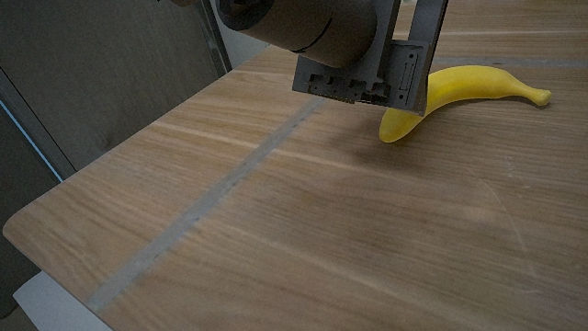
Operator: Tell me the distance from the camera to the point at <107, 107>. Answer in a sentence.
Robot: The distance from the camera to the point at <107, 107> comes out to 1669 mm.
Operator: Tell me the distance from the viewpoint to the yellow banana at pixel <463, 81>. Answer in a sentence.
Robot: The distance between the lens and the yellow banana at pixel <463, 81> is 372 mm.
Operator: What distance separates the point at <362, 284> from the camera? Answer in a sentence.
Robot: Along the camera's viewing axis, the point at <362, 284> is 241 mm out.
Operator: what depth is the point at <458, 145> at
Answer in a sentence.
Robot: The point at <458, 145> is at a depth of 334 mm.
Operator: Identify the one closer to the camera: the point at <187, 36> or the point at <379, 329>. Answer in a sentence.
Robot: When the point at <187, 36> and the point at <379, 329> are compared by distance to the camera, the closer is the point at <379, 329>.
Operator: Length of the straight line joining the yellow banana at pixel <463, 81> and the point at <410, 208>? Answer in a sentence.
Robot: The 3D distance between the yellow banana at pixel <463, 81> and the point at <410, 208> comes to 170 mm.
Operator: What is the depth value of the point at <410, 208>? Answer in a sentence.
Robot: The distance from the camera to the point at <410, 208> is 286 mm.
